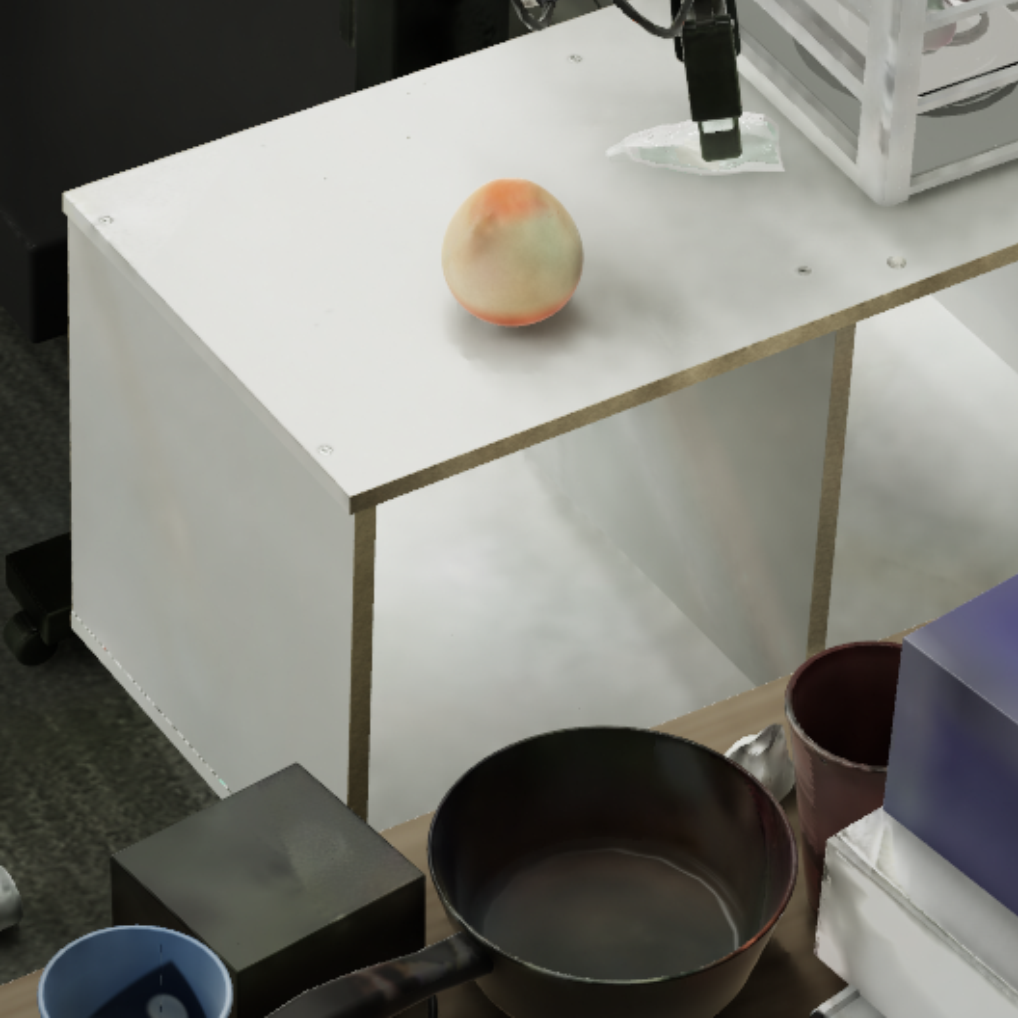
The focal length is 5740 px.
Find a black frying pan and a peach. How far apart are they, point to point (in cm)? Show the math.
Black frying pan: at (523, 868), depth ~ 279.1 cm
Peach: at (496, 253), depth ~ 296.5 cm
Gap across the image ~ 30.0 cm
Depth gap = 296.5 - 279.1 = 17.4 cm
Straight-line distance = sqrt(gap across the image**2 + depth gap**2) = sqrt(30.0**2 + 17.4**2) = 34.7 cm
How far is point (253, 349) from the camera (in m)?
2.981
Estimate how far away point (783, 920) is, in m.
2.780
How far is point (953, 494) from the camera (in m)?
3.393
